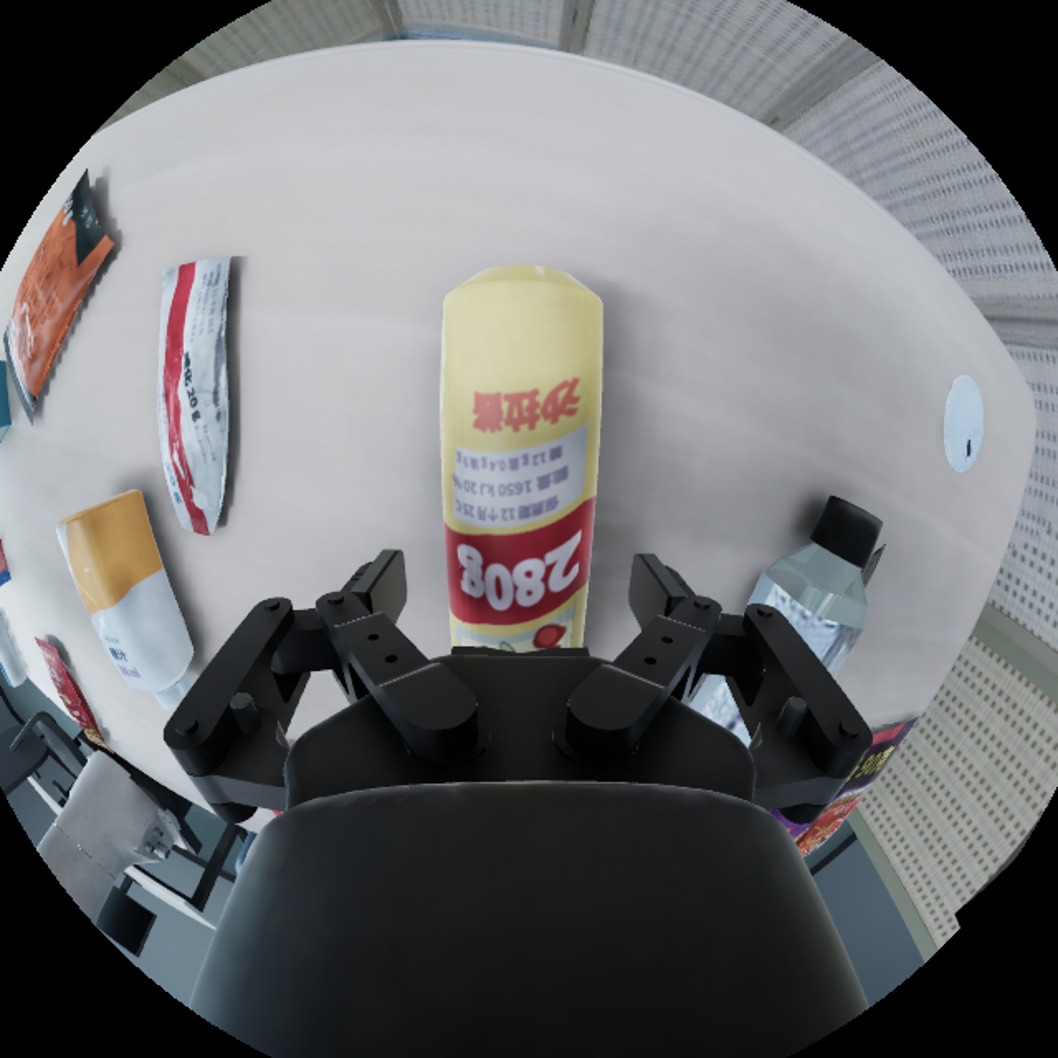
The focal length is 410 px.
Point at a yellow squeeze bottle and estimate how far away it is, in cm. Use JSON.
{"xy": [501, 387], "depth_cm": 11.3}
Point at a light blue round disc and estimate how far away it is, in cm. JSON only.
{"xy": [957, 404], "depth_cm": 16.1}
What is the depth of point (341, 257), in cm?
14.2
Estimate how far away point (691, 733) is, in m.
0.062
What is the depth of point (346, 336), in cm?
15.5
